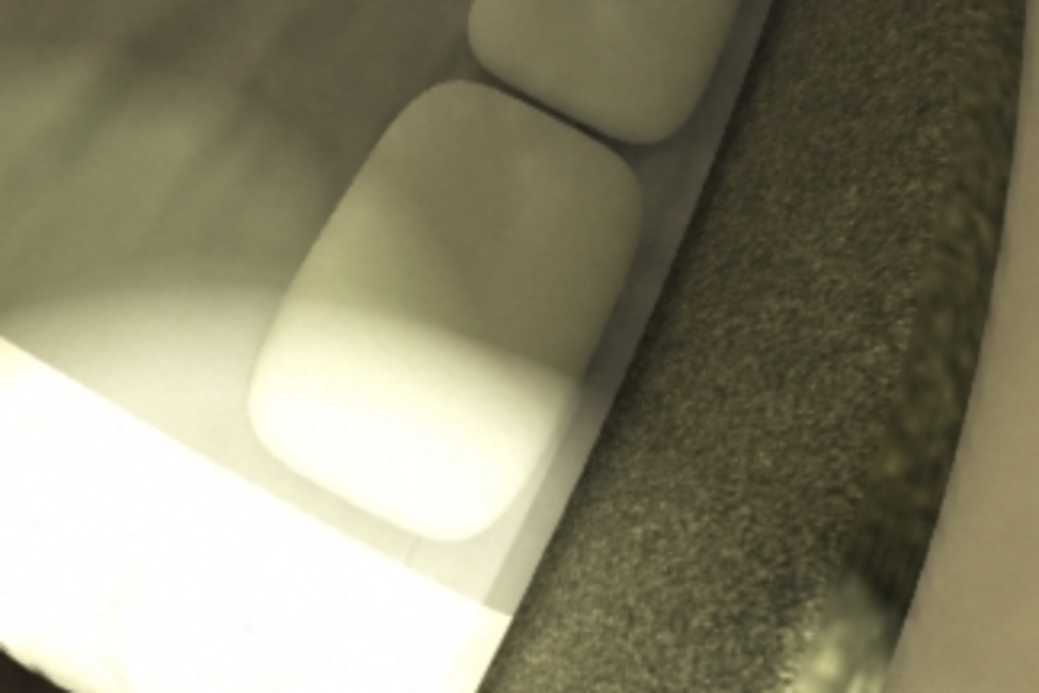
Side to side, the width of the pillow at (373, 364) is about 40.4 cm.
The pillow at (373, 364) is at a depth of 114.1 cm.
